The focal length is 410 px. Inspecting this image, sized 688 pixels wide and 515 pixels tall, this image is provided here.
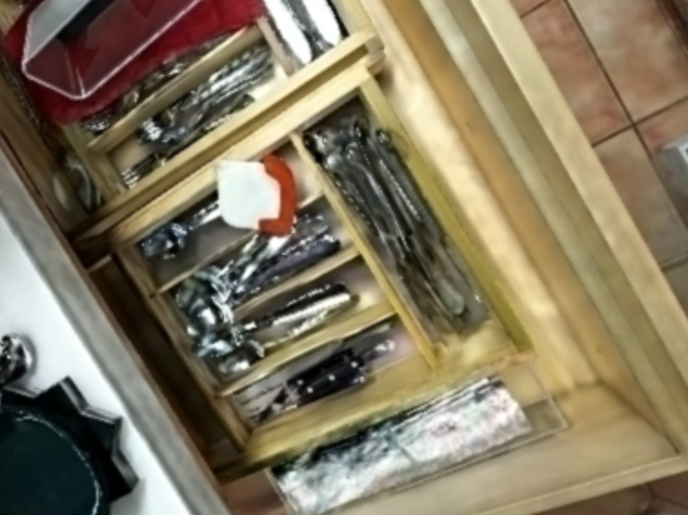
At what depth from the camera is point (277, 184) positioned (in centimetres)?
38.1

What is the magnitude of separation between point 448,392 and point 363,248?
0.16 metres

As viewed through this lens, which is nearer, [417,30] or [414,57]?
[417,30]

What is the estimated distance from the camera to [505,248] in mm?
457

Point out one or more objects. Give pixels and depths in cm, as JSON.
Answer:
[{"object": "knife", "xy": [332, 33], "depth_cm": 38.4}, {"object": "silver package", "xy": [332, 472], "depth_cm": 46.3}]

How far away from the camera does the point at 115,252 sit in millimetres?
401

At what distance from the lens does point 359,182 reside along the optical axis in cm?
38.1

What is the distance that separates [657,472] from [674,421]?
0.04 metres

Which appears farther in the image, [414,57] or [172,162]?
[414,57]

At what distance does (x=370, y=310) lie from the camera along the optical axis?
1.471ft

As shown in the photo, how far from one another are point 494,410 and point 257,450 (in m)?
0.24

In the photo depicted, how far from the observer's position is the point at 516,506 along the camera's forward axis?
397 millimetres

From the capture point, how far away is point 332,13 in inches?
15.04

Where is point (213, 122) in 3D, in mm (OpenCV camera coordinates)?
(-142, -144, 409)

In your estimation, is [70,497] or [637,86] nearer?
[70,497]

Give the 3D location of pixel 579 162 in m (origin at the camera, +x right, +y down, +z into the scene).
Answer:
(0.137, -0.061, 0.288)

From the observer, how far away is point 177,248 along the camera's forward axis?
0.42 meters

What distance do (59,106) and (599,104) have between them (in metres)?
1.16
